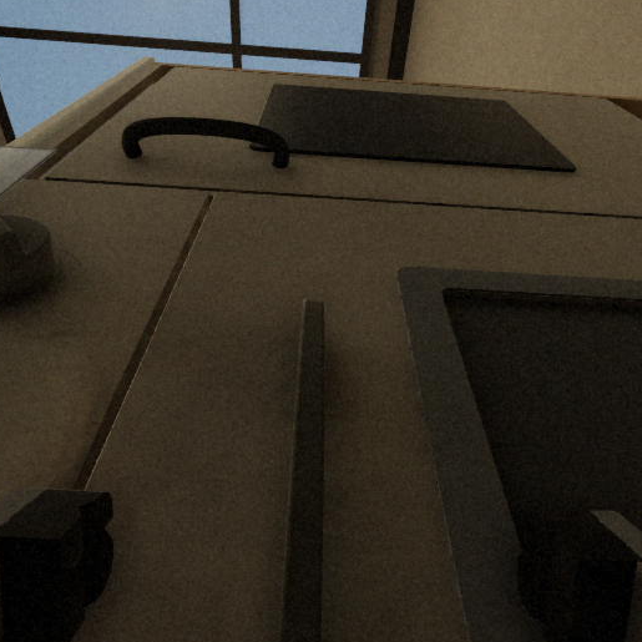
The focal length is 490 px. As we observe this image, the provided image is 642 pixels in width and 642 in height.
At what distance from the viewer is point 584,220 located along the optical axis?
0.24 meters

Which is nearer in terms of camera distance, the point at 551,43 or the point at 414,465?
the point at 414,465

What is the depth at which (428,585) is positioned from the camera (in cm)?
9.6

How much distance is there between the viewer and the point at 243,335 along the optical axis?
154mm

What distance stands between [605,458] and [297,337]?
0.09 m

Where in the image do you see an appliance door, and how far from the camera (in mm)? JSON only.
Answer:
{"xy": [616, 147], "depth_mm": 343}

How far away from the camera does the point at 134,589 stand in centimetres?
9.3

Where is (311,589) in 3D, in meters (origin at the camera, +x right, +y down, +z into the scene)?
(-0.001, 0.039, 0.071)

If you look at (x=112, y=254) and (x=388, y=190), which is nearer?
(x=112, y=254)

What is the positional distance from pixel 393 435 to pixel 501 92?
43.3 centimetres

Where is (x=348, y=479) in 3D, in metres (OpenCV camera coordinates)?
(0.006, 0.038, 0.115)

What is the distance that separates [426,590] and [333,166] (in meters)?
0.23

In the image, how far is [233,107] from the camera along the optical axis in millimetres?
361

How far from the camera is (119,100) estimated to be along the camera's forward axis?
14.22 inches

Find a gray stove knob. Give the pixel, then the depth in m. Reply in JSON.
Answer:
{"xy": [6, 262], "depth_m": 0.155}

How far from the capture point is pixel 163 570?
96 millimetres

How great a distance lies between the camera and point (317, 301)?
0.462ft

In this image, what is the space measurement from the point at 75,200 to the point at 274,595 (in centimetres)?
20.1

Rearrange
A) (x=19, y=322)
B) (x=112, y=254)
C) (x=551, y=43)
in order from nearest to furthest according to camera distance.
(x=19, y=322) → (x=112, y=254) → (x=551, y=43)
